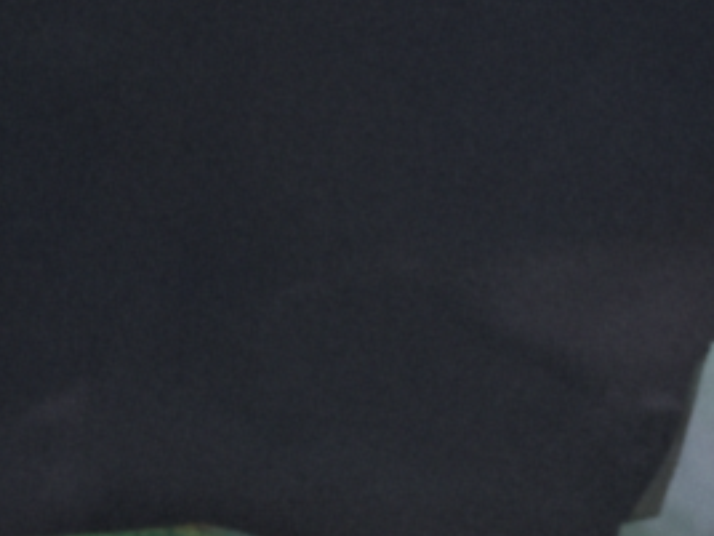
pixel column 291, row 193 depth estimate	15 inches
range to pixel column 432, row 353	15 inches
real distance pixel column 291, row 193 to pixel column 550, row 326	2 inches
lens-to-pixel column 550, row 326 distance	15 inches
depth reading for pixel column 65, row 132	15 inches
